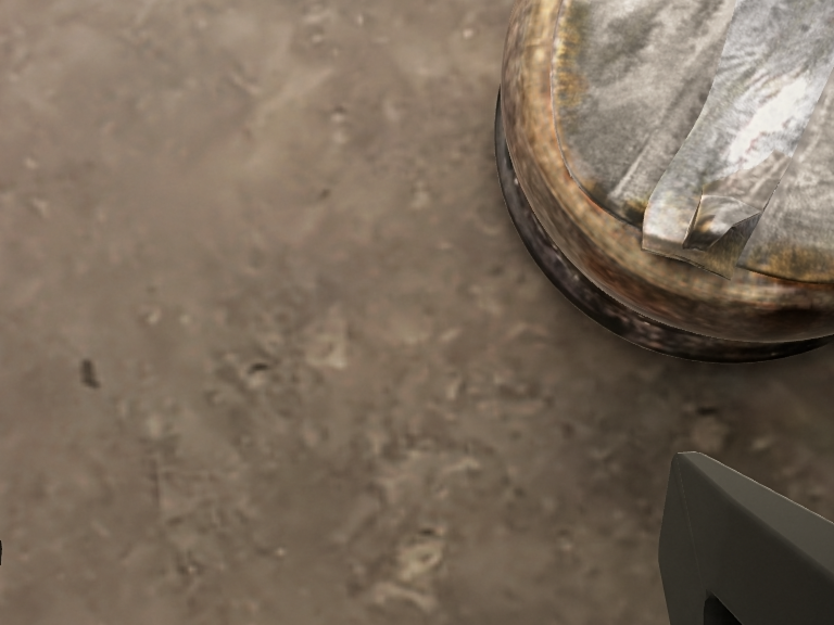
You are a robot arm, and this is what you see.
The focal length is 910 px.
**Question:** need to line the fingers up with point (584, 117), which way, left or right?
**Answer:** right

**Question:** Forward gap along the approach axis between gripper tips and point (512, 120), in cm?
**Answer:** 18.7 centimetres

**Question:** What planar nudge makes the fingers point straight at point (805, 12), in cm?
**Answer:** right 11.3 centimetres / up 2.3 centimetres

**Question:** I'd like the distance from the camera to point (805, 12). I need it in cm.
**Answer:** 24.2 centimetres

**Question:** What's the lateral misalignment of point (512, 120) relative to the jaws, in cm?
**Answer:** right 3.7 centimetres

